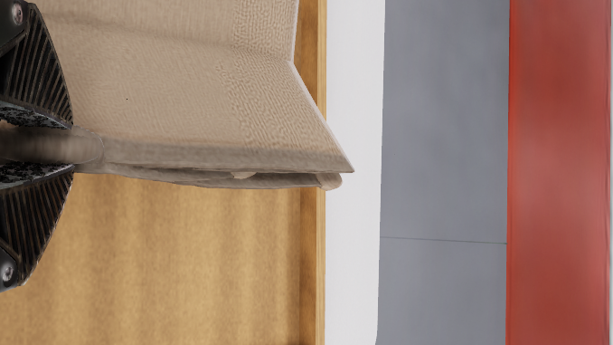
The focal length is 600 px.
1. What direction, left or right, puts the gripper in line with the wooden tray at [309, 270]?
To bring the tool in line with the wooden tray at [309, 270], nudge it right.
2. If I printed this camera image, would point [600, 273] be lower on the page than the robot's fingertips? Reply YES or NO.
YES.
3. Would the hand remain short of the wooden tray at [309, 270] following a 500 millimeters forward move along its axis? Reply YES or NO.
NO
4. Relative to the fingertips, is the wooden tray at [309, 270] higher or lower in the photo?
The wooden tray at [309, 270] is lower in the photo.
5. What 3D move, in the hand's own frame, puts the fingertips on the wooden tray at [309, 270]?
The hand-frame displacement from the fingertips to the wooden tray at [309, 270] is 74 millimeters to the right, 75 millimeters down and 201 millimeters forward.
